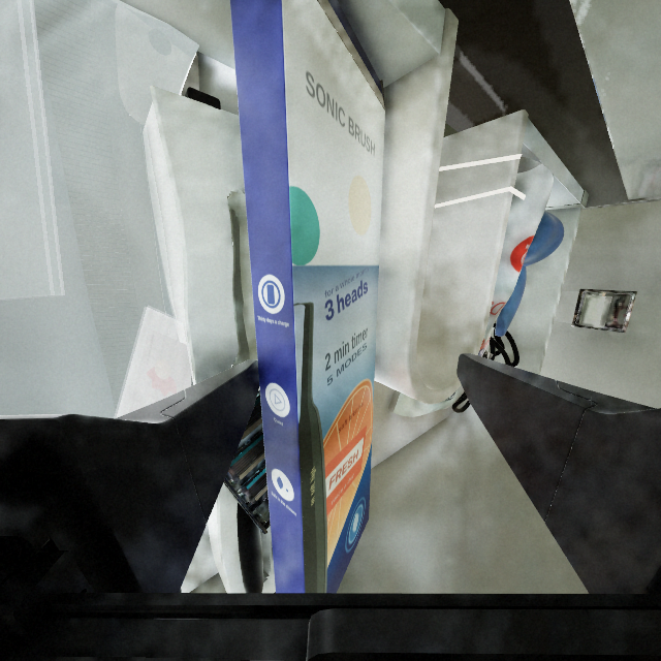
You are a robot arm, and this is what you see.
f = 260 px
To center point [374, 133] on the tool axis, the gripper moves 0.9 cm to the right and 10.2 cm up.
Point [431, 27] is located 14.9 cm from the end effector's fingertips.
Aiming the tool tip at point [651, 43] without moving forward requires 13.1 cm to the right and 13.5 cm up.
